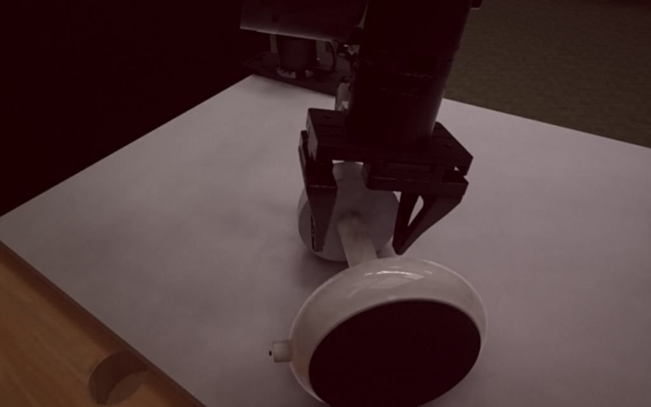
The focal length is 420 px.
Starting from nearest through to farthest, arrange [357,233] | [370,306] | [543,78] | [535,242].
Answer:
[370,306] < [357,233] < [535,242] < [543,78]

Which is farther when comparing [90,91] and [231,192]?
[90,91]

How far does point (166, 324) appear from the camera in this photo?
34.5 cm

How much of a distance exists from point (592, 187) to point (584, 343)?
0.663 ft

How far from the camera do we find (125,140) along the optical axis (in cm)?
155.5

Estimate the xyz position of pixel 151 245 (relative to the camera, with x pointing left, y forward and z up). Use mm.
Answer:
(171, 415, -41)

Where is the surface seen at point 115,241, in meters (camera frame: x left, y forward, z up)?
(0.209, 0.420, -0.038)

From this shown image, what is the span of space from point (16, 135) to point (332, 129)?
1279 millimetres

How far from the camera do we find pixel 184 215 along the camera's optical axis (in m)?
0.446

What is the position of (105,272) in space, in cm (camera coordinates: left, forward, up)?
(20.4, 39.1, -6.4)

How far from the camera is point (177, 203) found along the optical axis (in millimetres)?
461

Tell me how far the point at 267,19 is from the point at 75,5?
4.292ft

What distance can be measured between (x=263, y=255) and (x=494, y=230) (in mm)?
223

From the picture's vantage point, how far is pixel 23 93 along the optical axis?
1.172m

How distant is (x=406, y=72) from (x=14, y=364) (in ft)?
1.254

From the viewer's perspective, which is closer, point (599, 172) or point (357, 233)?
point (357, 233)

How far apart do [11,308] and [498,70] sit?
2.058 metres

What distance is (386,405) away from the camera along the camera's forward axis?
0.267m

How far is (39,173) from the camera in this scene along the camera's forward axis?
1305 millimetres

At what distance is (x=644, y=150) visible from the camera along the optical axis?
1.621 feet

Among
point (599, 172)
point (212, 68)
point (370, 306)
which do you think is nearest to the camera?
point (370, 306)

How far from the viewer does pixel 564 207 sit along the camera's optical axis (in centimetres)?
42.7

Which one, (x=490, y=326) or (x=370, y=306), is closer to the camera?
(x=370, y=306)
